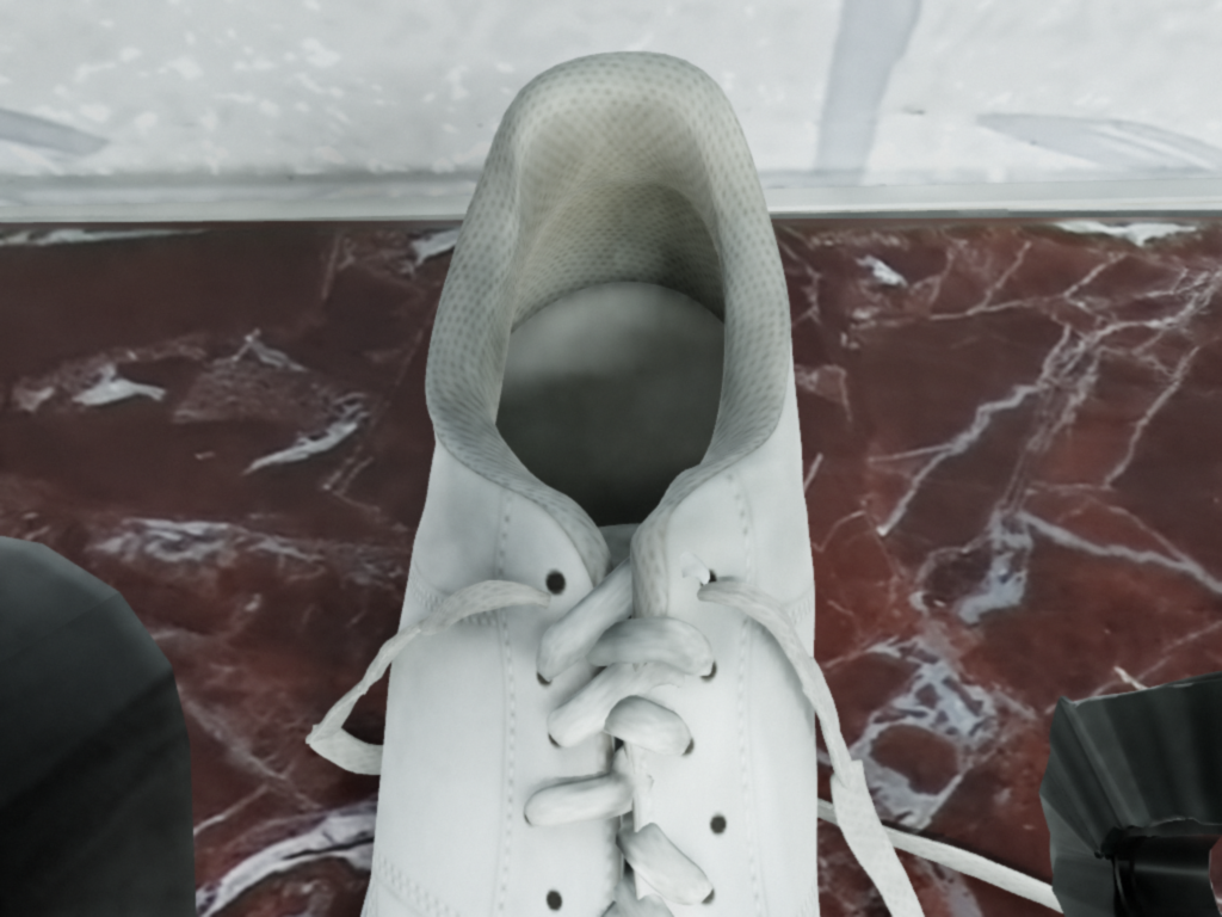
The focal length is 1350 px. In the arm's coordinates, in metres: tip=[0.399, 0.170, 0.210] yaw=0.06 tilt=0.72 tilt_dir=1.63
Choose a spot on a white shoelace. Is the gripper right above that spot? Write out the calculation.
White shoelace: at (328, 731)
Where the gripper would land: below the image
Offset right in the image ≈ -0.049 m
Offset up in the image ≈ 0.080 m
Image right, in the arm's axes = (cos(yaw), sin(yaw)) = (cos(0.06), sin(0.06)) = (0.998, 0.060)
Image up, in the arm's axes = (-sin(yaw), cos(yaw)) = (-0.060, 0.998)
Move = offset right × image right + offset up × image up = -0.049 × (0.998, 0.060) + 0.080 × (-0.060, 0.998) = (-0.054, 0.077) m
New position = tip + move = (0.399, 0.170) + (-0.054, 0.077) = (0.345, 0.247) m
Length of the move = √((-0.054)² + 0.077²) = 0.094 m
Lined up (within 0.02 m)? 0.094 ≥ 0.02, so no
